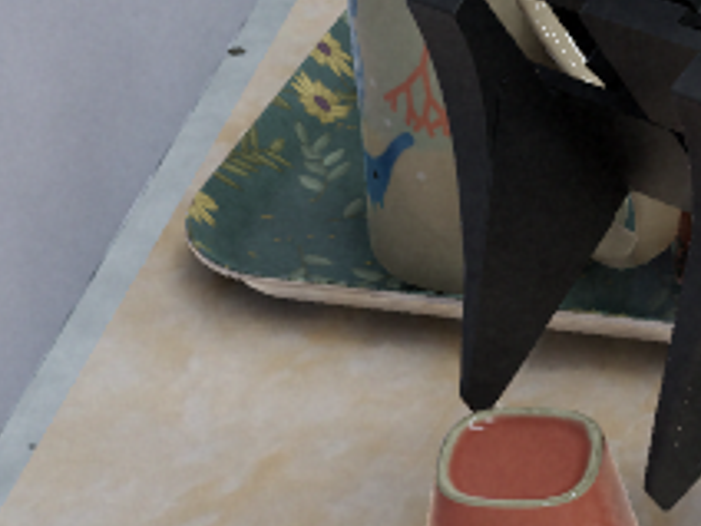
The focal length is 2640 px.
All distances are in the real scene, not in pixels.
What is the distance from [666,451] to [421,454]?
0.606 feet

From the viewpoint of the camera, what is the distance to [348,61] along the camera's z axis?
1062 millimetres

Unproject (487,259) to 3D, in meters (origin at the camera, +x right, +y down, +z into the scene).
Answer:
(0.037, -0.001, 0.714)

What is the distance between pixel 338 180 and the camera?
3.260ft

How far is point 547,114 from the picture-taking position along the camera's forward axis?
0.717 meters

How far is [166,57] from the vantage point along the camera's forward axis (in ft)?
3.508

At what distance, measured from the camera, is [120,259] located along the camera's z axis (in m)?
1.005

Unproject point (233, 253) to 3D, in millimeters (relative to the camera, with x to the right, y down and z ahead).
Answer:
(-43, -4, 961)

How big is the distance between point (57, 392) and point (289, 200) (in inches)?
4.68

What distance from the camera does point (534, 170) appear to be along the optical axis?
2.354 feet

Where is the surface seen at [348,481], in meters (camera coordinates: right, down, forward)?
(-0.001, 0.069, 0.843)

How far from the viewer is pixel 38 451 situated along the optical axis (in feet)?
2.884

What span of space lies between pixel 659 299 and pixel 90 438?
0.197m

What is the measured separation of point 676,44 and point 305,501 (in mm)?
256

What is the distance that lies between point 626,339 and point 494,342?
0.173 m

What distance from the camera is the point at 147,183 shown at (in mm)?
1050

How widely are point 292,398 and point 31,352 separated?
11.2cm

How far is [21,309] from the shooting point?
0.934 meters
